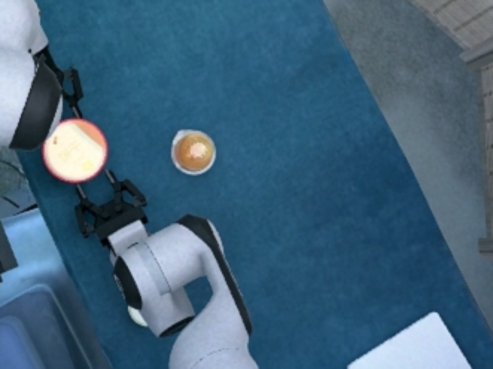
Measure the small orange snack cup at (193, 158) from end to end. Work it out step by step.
Actual size ≈ 9.1 cm
Edge pixels: (193, 130), (193, 175)
Size in pixels = 175 − 130 = 45 px
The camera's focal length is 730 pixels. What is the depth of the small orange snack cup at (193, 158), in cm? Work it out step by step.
Depth = focal length × actual size ÷ size in pixels = 730 × 9.1 ÷ 45 = 147.6 cm
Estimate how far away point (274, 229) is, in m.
1.47
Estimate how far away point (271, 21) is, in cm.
153.7
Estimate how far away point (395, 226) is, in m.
1.50
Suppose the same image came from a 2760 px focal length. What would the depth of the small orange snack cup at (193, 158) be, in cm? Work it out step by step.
Depth = focal length × actual size ÷ size in pixels = 2760 × 9.1 ÷ 45 = 558.1 cm
